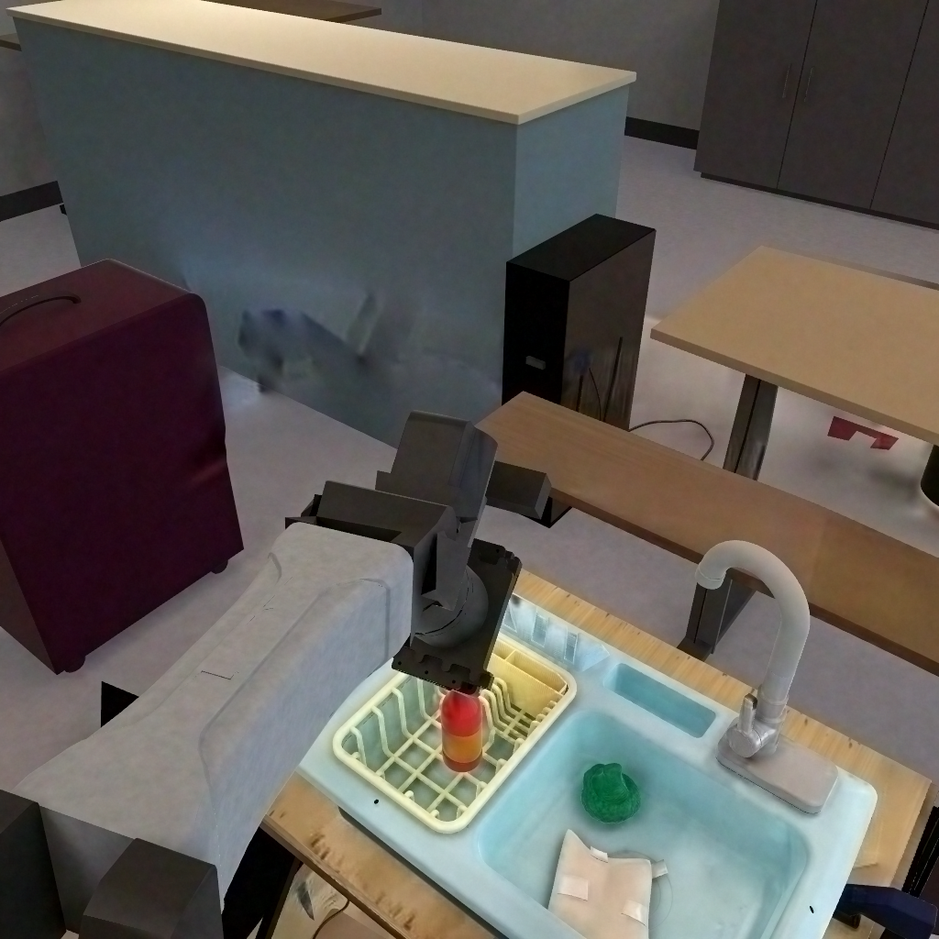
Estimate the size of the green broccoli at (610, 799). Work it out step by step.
Actual size ≈ 4.8 cm
Edges: (610, 762), (610, 823)
Size in pixels = 823 - 762 = 61 px
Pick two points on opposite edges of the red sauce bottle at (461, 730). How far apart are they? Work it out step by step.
Actual size ≈ 3.2 cm
Edges: (441, 730), (482, 730)
Size in pixels = 482 - 441 = 41 px
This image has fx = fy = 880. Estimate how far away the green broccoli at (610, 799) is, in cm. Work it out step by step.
Depth = focal length * actual size / size in pixels = 880 * 4.8 / 61 = 69.2 cm
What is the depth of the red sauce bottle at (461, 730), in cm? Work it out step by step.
Depth = focal length * actual size / size in pixels = 880 * 3.2 / 41 = 68.7 cm
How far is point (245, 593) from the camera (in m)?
0.366
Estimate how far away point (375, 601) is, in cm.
38.0
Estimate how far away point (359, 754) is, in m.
0.699
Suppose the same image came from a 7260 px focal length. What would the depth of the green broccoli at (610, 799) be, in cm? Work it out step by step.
Depth = focal length * actual size / size in pixels = 7260 * 4.8 / 61 = 571.3 cm
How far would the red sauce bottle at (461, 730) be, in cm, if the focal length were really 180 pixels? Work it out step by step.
Depth = focal length * actual size / size in pixels = 180 * 3.2 / 41 = 14.0 cm
